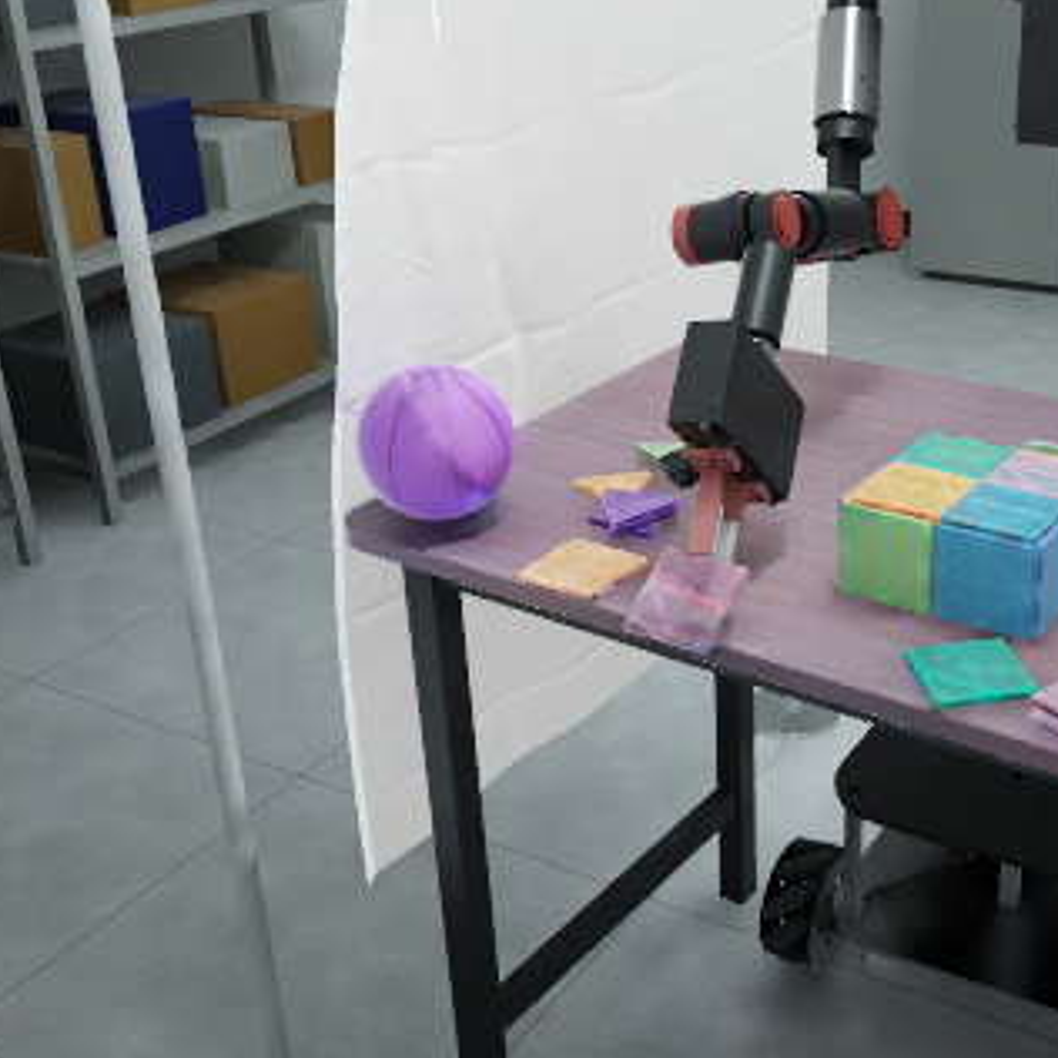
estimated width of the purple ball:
13.2 cm
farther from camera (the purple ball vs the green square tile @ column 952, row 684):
the purple ball
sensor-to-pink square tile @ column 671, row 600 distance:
116.6 cm
